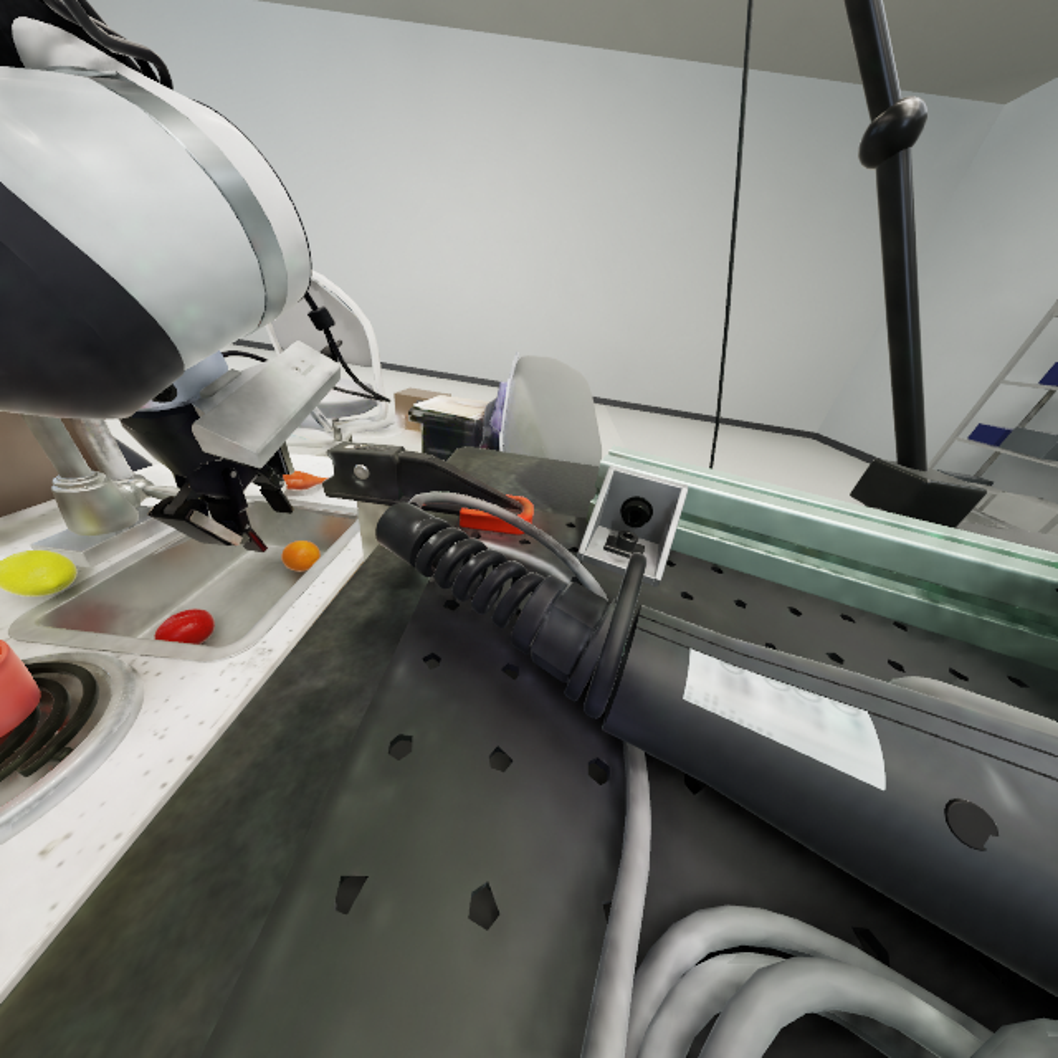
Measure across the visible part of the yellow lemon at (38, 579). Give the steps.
Real size ≈ 3.9 cm
Edge pixels: (38, 550), (38, 596)
Size in pixels = 596 - 550 = 46 px
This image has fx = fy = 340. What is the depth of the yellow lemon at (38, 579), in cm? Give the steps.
Depth = focal length × real size / size in pixels = 340 × 3.9 / 46 = 28.8 cm
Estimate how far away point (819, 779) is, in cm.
6.3
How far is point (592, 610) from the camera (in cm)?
9.1
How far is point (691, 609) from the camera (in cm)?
14.5
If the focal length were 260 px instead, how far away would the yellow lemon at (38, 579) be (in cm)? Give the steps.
Depth = focal length × real size / size in pixels = 260 × 3.9 / 46 = 22.0 cm
